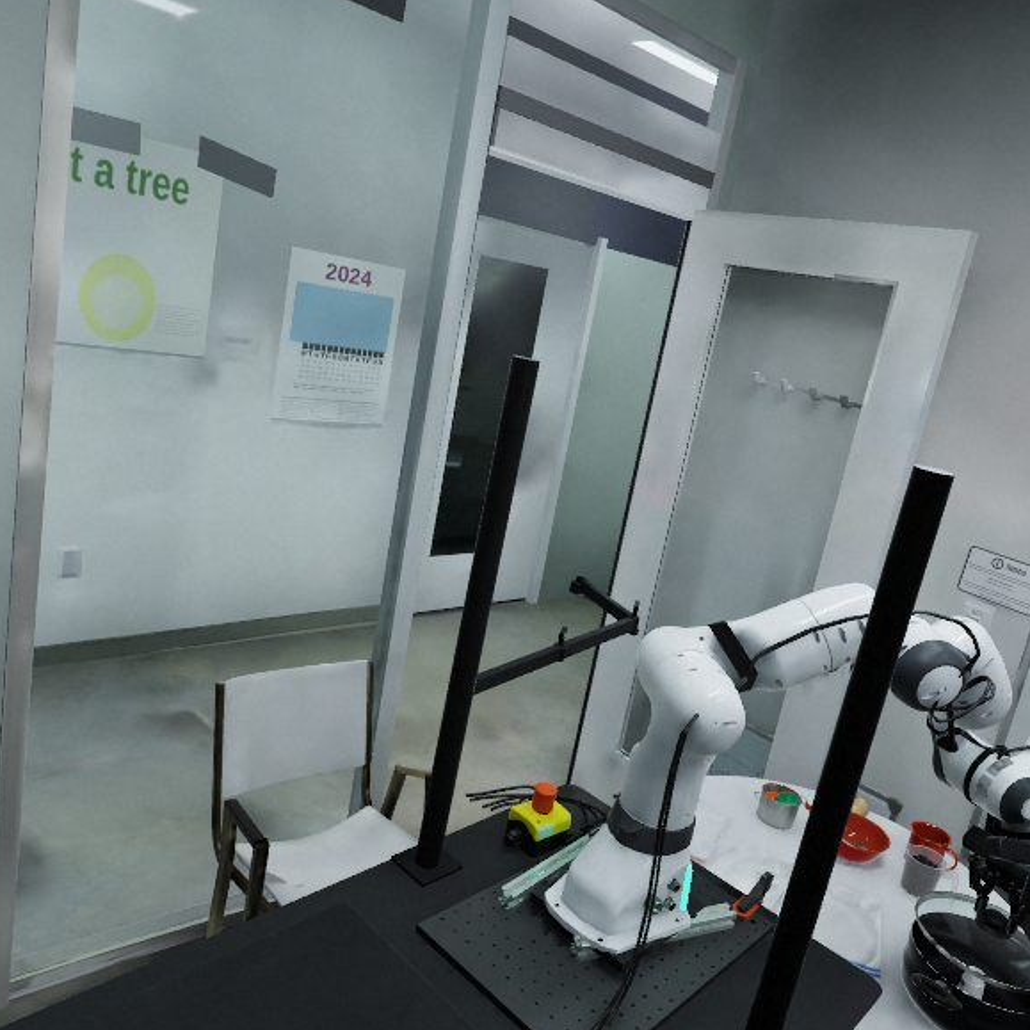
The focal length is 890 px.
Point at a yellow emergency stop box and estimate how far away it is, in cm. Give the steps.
Location: (532, 838)
Endpoints: (505, 828), (567, 828)
Span in pixels = 567 − 505 = 62 px
Real span ≈ 10.0 cm
Distance from the camera = focal length × real span / span in pixels = 890 × 10.0 / 62 = 143.5 cm
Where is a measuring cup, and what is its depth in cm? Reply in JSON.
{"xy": [925, 881], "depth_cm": 188.6}
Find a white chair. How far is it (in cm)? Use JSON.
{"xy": [248, 756], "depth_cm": 224.8}
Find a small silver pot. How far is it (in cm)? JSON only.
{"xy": [781, 819], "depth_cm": 206.2}
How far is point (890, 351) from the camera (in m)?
2.381
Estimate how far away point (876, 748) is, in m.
2.630
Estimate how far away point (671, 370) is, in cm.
293.7
